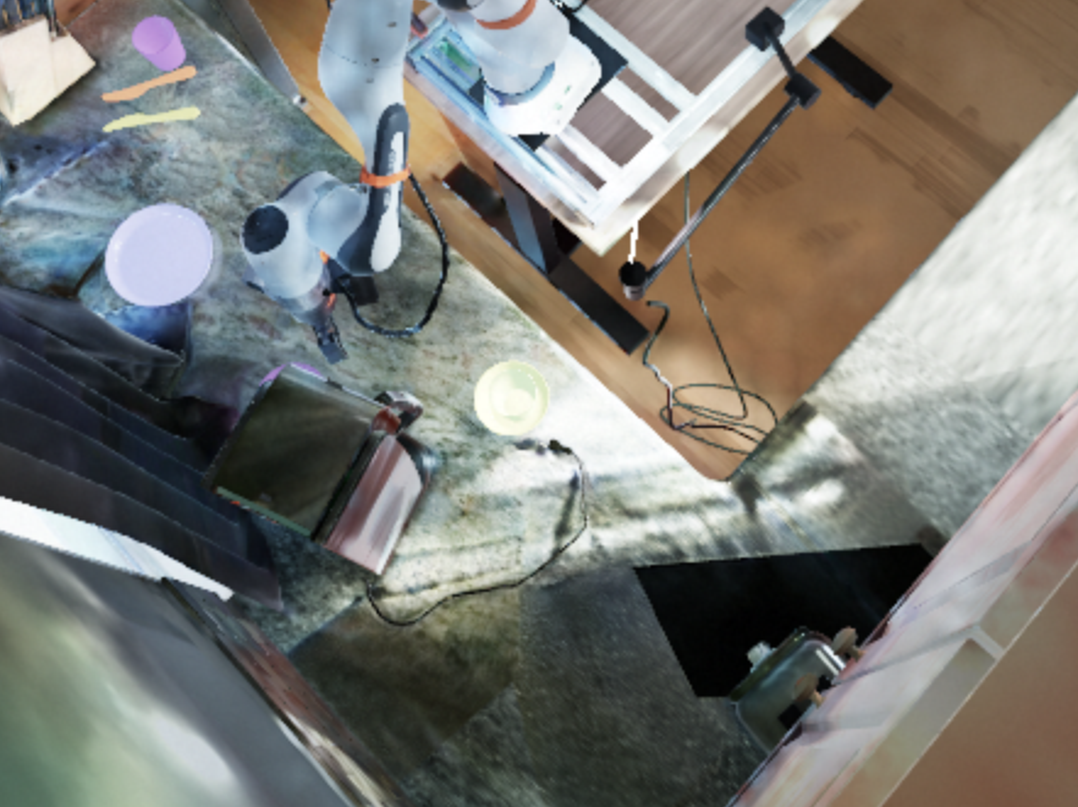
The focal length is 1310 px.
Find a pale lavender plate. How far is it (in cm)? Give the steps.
Location: (182, 257)
Opposite edges: (105, 255), (212, 255)
Apparent size = 212 − 105 = 107 px
Actual size ≈ 18.3 cm
Distance = focal length × actual size ÷ apparent size = 1310 × 18.3 ÷ 107 = 224.0 cm
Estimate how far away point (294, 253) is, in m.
1.804
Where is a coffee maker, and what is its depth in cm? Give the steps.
Location: (350, 490)
Opposite edges: (291, 530), (359, 394)
Apparent size = √((359 − 291)² + (530 − 394)²) = 152 px
Actual size ≈ 20.0 cm
Distance = focal length × actual size ÷ apparent size = 1310 × 20.0 ÷ 152 = 172.4 cm
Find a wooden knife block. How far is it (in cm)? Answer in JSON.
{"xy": [28, 64], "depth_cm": 227.3}
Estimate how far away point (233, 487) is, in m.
1.729
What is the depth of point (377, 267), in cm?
183.1
